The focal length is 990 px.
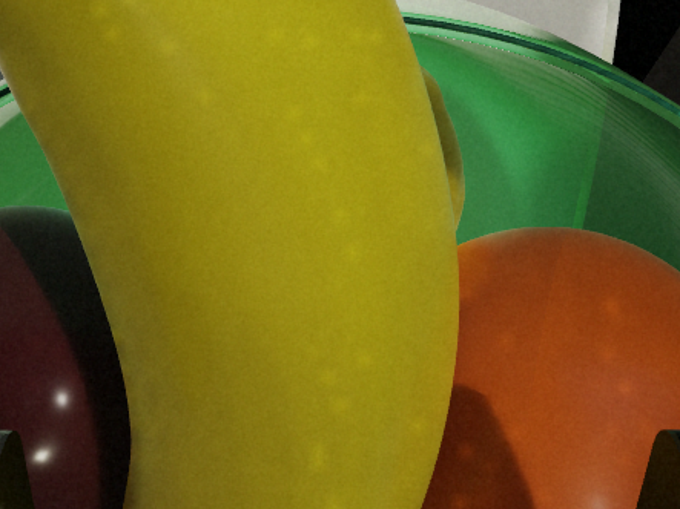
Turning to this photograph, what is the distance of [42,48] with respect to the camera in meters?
0.07

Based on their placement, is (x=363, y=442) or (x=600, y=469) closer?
(x=363, y=442)

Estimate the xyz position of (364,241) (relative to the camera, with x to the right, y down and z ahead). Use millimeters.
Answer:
(2, -1, 84)

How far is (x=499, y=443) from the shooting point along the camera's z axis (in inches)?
4.97

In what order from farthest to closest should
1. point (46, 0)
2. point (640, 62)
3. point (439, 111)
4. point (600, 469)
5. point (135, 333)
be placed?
point (640, 62)
point (439, 111)
point (600, 469)
point (135, 333)
point (46, 0)

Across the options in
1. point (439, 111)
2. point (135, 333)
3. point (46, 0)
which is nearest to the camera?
point (46, 0)

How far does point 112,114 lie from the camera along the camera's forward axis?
0.241 feet

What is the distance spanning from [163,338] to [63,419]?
0.05m

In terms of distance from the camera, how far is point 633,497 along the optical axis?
124 mm

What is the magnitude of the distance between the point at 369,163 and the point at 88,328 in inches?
2.56

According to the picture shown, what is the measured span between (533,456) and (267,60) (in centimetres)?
7.1

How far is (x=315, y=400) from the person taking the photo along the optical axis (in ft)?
0.29

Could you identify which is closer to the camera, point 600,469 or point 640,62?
point 600,469

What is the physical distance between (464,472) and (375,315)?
4.7cm

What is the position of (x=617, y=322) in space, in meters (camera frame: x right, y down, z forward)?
(0.037, 0.009, 0.134)

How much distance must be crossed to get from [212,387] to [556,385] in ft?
0.18

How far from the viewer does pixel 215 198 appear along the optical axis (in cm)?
7.7

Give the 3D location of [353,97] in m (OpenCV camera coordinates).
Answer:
(0.001, -0.013, 0.080)

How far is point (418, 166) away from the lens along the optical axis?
89 millimetres

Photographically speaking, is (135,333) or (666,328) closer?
(135,333)

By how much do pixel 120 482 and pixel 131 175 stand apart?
0.07 meters

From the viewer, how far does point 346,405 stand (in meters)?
0.09

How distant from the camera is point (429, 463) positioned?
4.26 inches
